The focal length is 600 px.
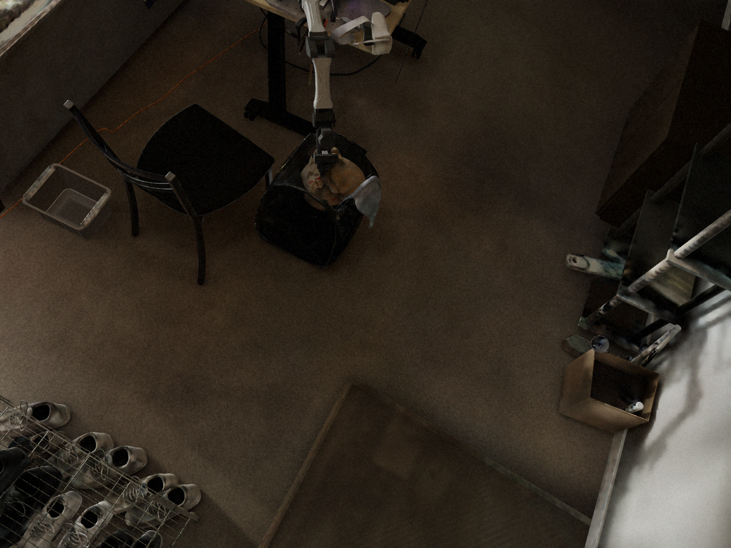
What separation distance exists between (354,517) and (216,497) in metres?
0.556

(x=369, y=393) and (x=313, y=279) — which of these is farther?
(x=313, y=279)

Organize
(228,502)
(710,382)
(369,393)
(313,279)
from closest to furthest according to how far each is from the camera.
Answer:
(710,382), (228,502), (369,393), (313,279)

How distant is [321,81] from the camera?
2178mm

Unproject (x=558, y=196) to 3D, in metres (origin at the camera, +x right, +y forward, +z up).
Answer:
(1.031, 3.211, 0.416)

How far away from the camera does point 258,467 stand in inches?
96.22

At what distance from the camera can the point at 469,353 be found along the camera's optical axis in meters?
2.772

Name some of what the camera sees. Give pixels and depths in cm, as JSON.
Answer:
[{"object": "black laundry basket", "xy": [332, 227], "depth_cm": 241.7}, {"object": "shoe rack", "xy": [171, 507], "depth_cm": 176.3}, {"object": "black chair", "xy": [185, 160], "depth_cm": 244.5}, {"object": "plastic box", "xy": [67, 209], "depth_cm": 279.9}, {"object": "tall shelves", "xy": [689, 228], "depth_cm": 228.3}, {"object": "cloth", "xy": [367, 198], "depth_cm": 240.4}]

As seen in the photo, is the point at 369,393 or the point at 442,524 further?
the point at 369,393

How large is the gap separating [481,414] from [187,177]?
160.6 cm

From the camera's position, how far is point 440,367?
107.23 inches

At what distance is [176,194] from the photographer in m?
2.029

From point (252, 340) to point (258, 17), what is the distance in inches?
76.32

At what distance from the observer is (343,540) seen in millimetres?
2373

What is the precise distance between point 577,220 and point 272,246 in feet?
5.215

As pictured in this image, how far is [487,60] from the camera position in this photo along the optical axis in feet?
11.652

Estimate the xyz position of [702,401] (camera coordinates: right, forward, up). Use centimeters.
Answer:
(122.0, 218.2, -46.0)

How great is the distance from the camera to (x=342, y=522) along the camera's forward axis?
239.9 cm
